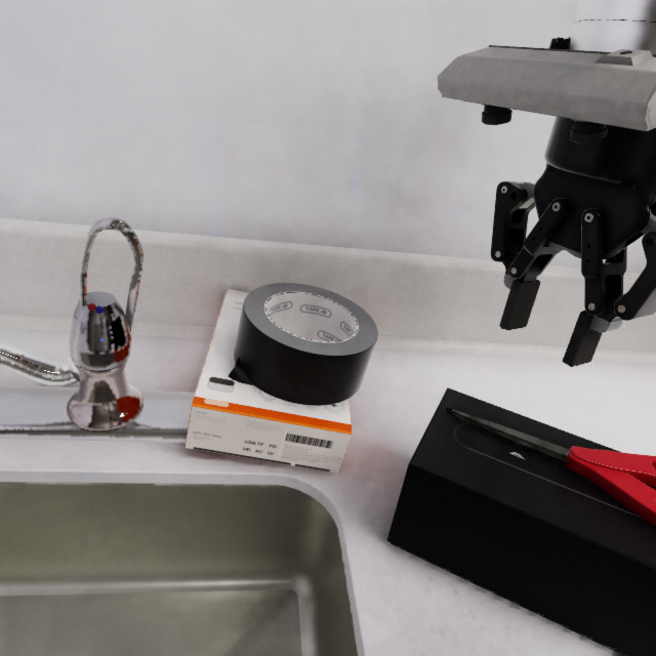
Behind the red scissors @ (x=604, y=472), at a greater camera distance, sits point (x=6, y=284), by 7.4 inches.
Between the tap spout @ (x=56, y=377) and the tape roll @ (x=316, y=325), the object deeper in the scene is the tape roll.
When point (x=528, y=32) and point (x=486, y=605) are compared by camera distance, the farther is point (x=528, y=32).
